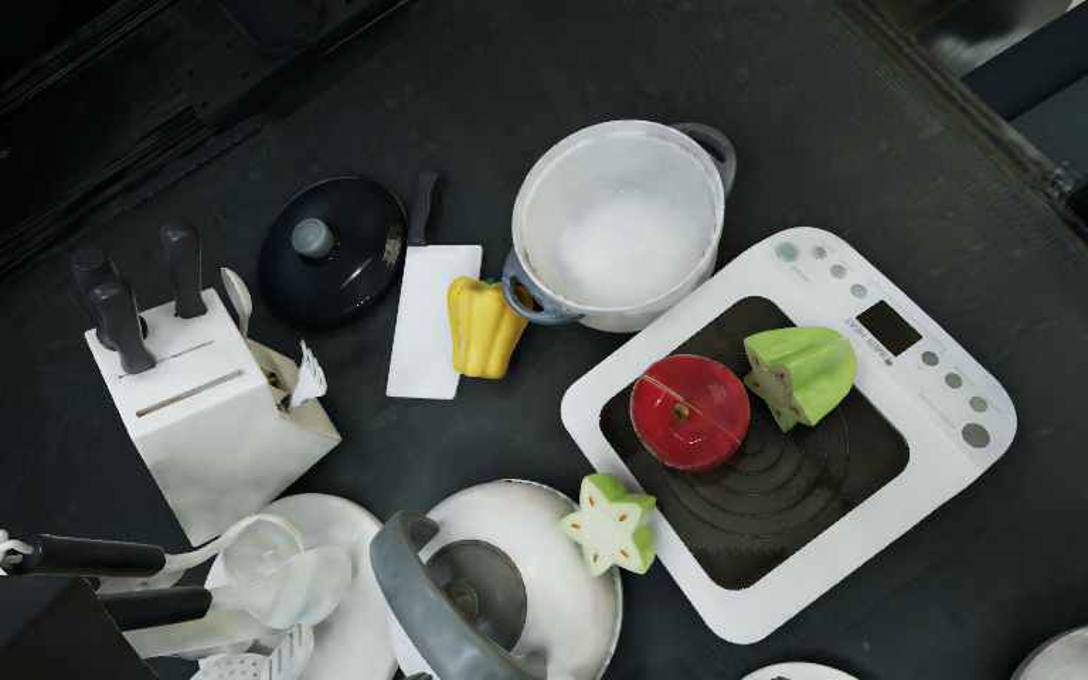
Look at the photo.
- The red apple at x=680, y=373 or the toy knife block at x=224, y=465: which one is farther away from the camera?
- That would be the toy knife block.
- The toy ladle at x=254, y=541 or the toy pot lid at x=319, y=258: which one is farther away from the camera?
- That would be the toy pot lid.
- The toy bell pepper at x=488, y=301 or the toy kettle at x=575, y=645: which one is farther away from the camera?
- That would be the toy bell pepper.
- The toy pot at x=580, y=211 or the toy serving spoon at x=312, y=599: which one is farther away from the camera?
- That would be the toy pot.
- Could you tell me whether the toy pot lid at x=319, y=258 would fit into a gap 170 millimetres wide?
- yes
